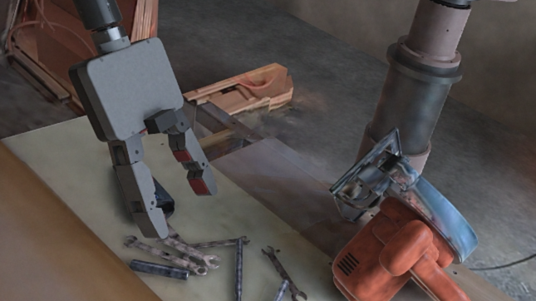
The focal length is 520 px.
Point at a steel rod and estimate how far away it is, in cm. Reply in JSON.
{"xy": [278, 295], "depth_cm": 81.1}
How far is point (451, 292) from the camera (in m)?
0.739
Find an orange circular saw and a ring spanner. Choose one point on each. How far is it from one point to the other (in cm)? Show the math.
Orange circular saw: at (403, 244), depth ~ 69.2 cm
Ring spanner: at (163, 254), depth ~ 84.1 cm
Offset across the image ~ 36.9 cm
Depth offset = 84.1 - 69.2 = 14.9 cm
Distance = sqrt(offset across the image**2 + depth offset**2) = sqrt(36.9**2 + 14.9**2) = 39.8 cm
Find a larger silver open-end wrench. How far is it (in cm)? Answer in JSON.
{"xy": [169, 242], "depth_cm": 85.5}
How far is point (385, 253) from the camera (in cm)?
70.1
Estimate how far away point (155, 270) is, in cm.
80.3
